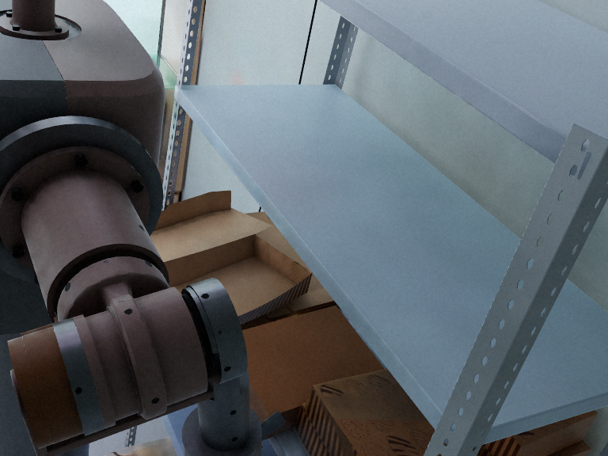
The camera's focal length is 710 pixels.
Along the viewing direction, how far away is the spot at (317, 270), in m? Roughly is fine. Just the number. 1.05
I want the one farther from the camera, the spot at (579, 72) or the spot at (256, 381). spot at (256, 381)
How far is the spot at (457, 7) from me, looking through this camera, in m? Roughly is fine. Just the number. 0.99
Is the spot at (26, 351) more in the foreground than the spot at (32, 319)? Yes
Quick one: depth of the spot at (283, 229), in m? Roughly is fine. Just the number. 1.14
